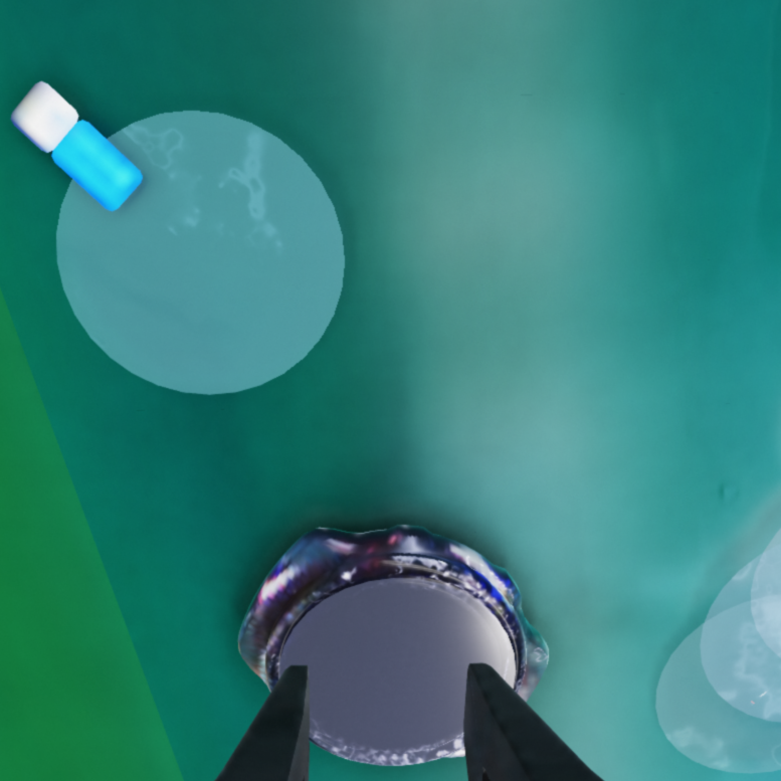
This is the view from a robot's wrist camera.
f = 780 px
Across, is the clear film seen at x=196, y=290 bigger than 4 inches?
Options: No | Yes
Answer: No
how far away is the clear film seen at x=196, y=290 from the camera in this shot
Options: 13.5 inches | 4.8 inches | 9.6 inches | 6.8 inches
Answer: 4.8 inches
